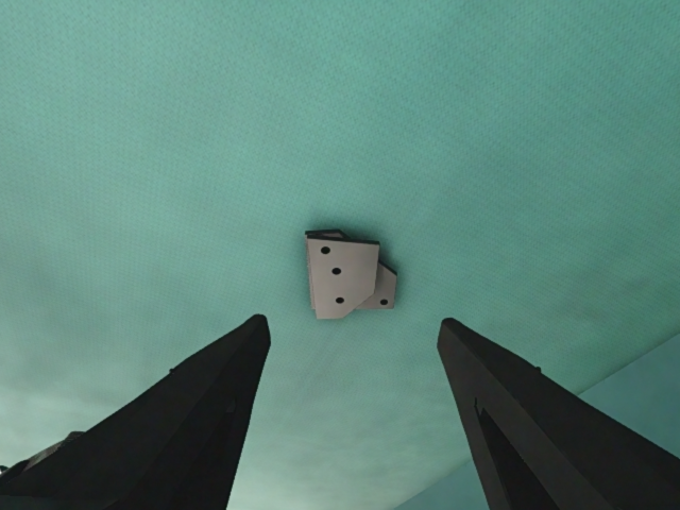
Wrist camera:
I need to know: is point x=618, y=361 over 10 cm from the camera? Yes.
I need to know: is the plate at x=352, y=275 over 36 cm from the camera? No.
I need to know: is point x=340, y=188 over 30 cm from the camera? No.
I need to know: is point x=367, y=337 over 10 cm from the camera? Yes.
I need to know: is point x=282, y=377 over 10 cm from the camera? Yes.
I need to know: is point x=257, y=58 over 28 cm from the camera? No.
